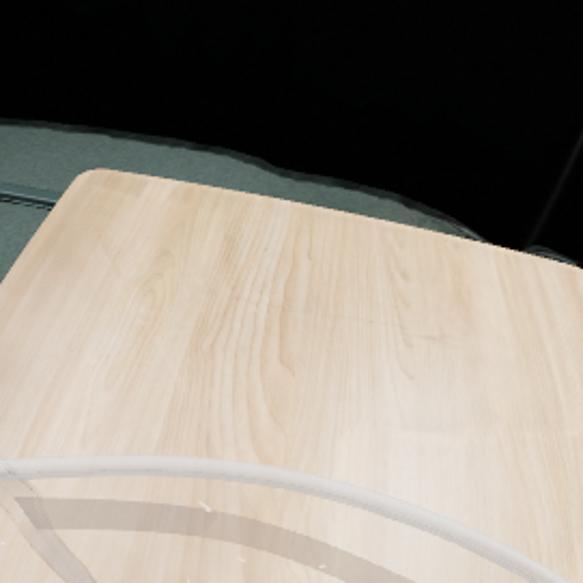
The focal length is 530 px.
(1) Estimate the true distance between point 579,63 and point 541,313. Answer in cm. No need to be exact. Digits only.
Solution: 110
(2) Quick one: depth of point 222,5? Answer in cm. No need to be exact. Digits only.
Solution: 147
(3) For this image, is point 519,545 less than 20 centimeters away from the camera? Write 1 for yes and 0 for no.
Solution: 0
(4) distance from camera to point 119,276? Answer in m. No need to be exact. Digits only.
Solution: 0.45
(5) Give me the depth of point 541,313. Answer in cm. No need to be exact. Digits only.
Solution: 50
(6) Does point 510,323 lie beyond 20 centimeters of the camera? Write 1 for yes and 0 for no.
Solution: 1
